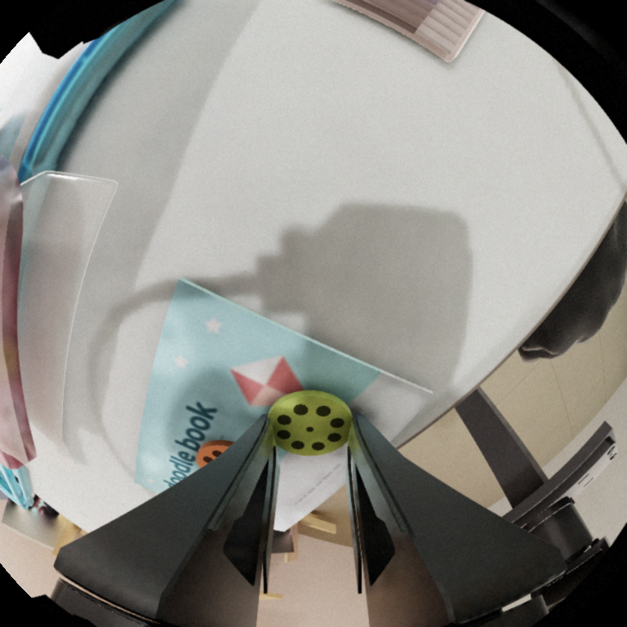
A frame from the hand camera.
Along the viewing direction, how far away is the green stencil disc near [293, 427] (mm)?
90

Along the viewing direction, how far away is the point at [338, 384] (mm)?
90

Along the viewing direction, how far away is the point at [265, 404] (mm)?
92

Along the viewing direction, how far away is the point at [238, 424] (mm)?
96

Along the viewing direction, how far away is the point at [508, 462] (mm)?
220

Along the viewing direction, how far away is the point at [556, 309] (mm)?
298

